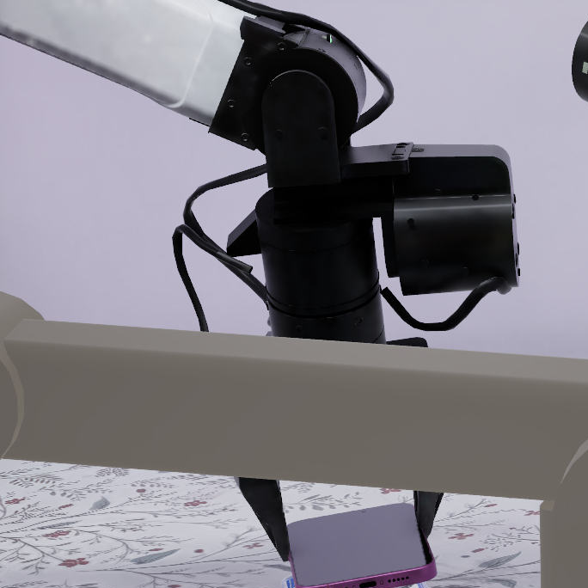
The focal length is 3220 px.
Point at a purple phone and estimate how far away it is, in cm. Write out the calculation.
Position in the image: (332, 569)
Endpoints: (290, 563), (427, 539)
Size in the image = √((427 − 290)² + (563 − 539)²) = 139 px
True size ≈ 7.1 cm
Distance = focal length × true size ÷ size in the image = 3220 × 7.1 ÷ 139 = 164.5 cm
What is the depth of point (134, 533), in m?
1.980
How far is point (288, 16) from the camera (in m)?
1.570
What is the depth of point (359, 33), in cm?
231.2
